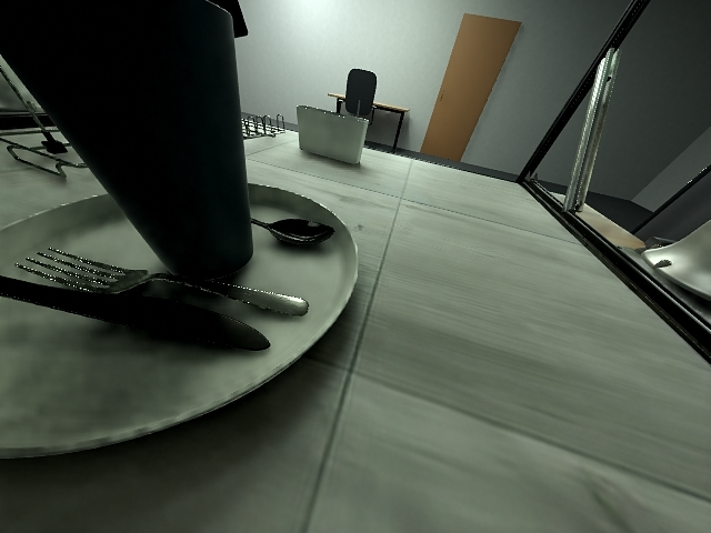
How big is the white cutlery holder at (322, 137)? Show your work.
True span ≈ 15.2 cm
Edges: (297, 127), (364, 142)
Span in the image = √((364 - 297)² + (142 - 127)²) = 69 px
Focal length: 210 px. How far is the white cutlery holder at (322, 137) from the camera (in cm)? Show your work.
Depth = focal length × true span / span in the image = 210 × 15.2 / 69 = 46.3 cm
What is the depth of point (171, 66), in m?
0.083
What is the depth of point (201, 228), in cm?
13.0
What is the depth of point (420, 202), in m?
0.358
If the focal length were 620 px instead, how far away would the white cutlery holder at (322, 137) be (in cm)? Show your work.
Depth = focal length × true span / span in the image = 620 × 15.2 / 69 = 136.6 cm
